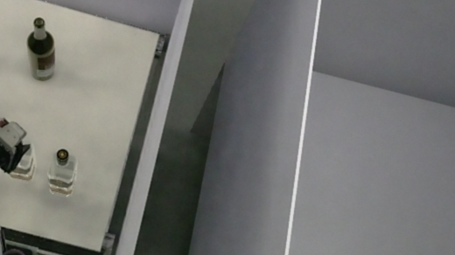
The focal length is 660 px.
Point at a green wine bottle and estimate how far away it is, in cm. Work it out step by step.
Position in the image: (39, 40)
Edge pixels: (27, 49), (54, 49)
Size in pixels = 54 - 27 = 27 px
Physical size ≈ 7.4 cm
Depth = focal length · physical size / size in pixels = 660 · 7.4 / 27 = 180.9 cm
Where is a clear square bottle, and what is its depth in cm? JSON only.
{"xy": [59, 180], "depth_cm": 168.3}
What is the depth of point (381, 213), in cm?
198.1
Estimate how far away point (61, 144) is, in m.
1.89
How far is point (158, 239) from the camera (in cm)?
260.4
